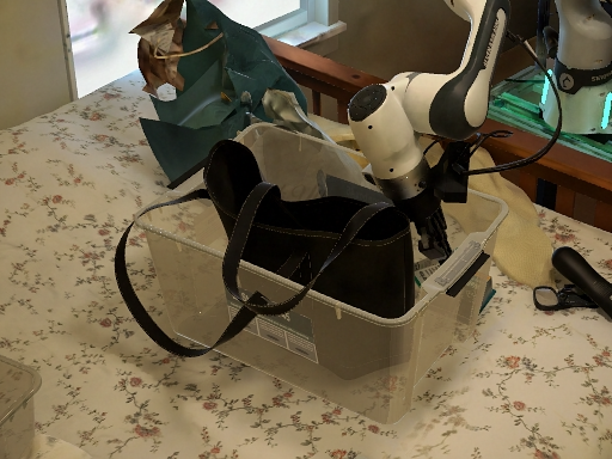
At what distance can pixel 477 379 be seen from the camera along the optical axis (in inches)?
79.66

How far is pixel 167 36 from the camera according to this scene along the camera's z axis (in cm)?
250.2

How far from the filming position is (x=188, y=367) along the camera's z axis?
6.841 ft

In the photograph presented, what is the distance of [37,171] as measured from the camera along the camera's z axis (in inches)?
100.68

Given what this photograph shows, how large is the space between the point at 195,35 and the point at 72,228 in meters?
0.47

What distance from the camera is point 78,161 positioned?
258.5 centimetres

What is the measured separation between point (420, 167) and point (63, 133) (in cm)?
108.2

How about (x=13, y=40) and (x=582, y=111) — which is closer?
(x=582, y=111)

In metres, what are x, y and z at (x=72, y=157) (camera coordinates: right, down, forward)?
(-0.505, -0.156, 2.598)

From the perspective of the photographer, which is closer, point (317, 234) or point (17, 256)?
point (317, 234)

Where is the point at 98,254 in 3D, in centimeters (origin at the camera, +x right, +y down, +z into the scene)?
(-40.8, 4.8, 236.6)

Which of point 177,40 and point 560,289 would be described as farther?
point 177,40

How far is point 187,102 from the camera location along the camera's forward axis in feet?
8.10

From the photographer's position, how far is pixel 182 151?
95.96 inches

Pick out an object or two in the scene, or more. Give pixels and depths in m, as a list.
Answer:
- black handheld gadget (576, 270): 2.168 m
- plastic bag (279, 108): 2.233 m
- black plastic gadget (552, 300): 2.169 m
- black bag (342, 240): 1.844 m

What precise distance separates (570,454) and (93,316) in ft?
2.92

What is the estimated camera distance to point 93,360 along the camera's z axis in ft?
6.92

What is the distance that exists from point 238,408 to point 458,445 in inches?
14.57
